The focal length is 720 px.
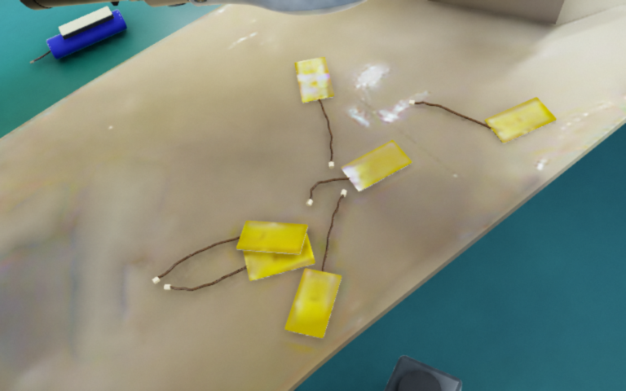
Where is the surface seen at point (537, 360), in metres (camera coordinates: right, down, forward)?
(0.336, 0.247, 1.072)

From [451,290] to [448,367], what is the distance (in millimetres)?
131

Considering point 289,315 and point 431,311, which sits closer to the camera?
point 289,315

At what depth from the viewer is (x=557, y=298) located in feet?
3.69

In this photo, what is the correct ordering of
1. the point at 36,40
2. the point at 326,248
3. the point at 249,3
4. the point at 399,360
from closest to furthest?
the point at 249,3 → the point at 326,248 → the point at 36,40 → the point at 399,360

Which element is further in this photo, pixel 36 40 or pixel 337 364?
pixel 337 364

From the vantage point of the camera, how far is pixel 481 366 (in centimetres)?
107.6

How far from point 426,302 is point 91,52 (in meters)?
0.72

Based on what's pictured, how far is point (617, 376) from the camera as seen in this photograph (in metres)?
1.04

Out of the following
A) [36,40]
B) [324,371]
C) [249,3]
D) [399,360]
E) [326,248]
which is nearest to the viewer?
[249,3]

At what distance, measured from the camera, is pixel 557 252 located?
1170mm

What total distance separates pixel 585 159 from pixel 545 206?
0.13 metres

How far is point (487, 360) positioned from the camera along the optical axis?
1.08 metres

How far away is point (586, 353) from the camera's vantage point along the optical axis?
1.07m

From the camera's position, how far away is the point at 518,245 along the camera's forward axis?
118.6cm

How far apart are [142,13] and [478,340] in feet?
2.41

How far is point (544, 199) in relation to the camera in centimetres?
123.0

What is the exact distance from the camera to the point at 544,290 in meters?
1.14

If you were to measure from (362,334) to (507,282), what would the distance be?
0.816ft

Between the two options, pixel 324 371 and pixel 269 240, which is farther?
pixel 324 371

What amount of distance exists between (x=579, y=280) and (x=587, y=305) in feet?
0.14

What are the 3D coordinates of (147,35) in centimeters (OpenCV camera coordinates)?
(-13.7, -13.3, 59.5)

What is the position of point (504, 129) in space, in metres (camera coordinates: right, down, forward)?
(0.125, -0.043, 0.468)
